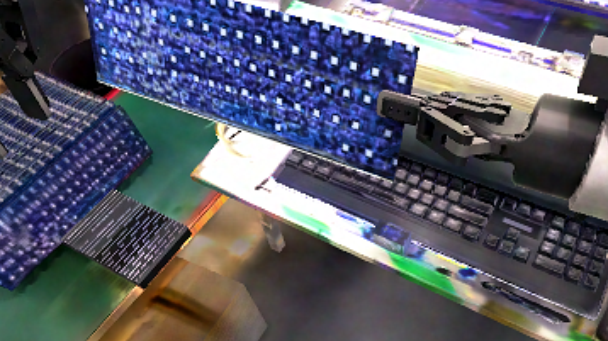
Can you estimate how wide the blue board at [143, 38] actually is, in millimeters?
About 125 mm.
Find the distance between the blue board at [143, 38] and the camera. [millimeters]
About 491 mm.
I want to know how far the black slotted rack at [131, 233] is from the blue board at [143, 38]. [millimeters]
About 482 mm.
